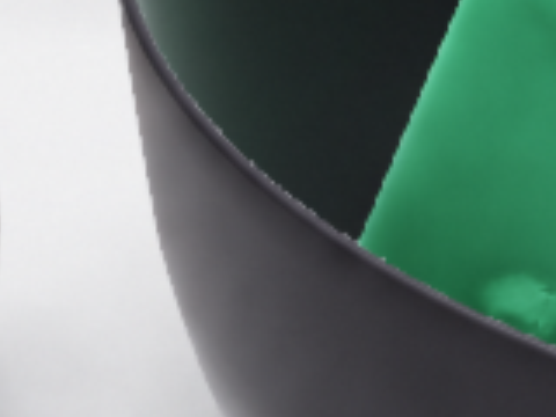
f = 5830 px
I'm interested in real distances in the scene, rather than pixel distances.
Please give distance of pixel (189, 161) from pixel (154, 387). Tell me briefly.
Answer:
Somewhere around 9 centimetres.
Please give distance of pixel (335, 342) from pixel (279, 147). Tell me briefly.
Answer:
Somewhere around 8 centimetres.
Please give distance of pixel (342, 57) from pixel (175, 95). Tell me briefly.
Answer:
Somewhere around 8 centimetres.
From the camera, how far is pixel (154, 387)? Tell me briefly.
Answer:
The depth is 59 centimetres.
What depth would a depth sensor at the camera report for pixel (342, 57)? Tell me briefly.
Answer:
Approximately 58 centimetres.
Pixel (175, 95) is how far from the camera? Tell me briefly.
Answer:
50 centimetres, roughly.
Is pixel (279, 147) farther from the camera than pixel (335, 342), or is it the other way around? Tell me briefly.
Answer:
Pixel (279, 147) is further.
